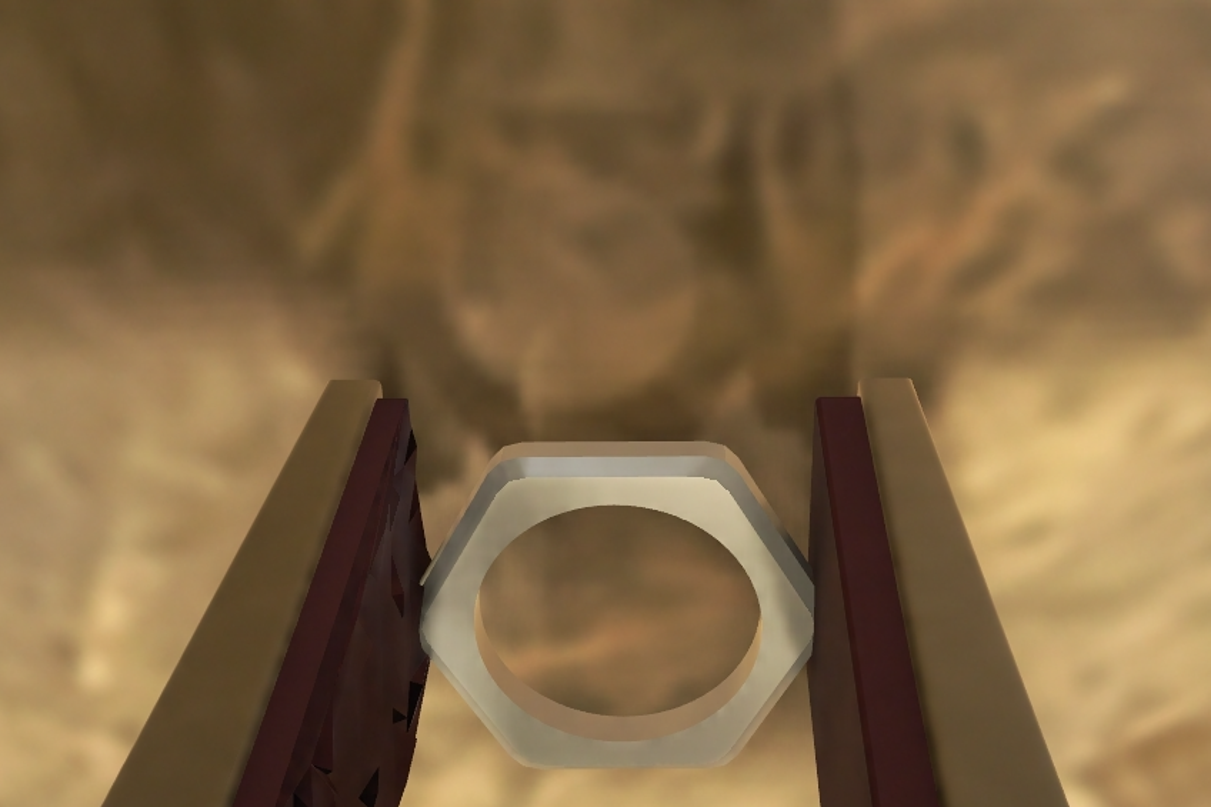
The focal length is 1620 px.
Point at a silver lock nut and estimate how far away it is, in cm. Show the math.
Position in the image: (454, 577)
Opposite edges: (422, 605), (813, 605)
Size in the image = 813 - 422 = 391 px
Real size ≈ 2.6 cm
Distance = focal length × real size / size in the image = 1620 × 2.6 / 391 = 10.8 cm
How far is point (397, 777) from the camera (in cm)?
10.2
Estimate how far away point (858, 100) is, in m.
0.116
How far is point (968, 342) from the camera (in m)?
0.123
